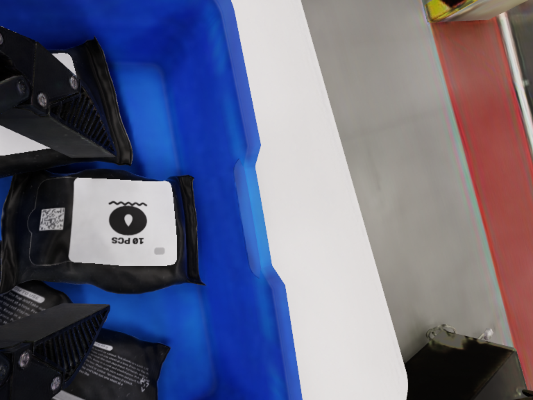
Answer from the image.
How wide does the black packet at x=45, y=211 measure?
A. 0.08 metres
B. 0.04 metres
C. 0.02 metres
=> A
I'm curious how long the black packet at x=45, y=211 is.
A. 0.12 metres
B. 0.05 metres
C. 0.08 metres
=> A
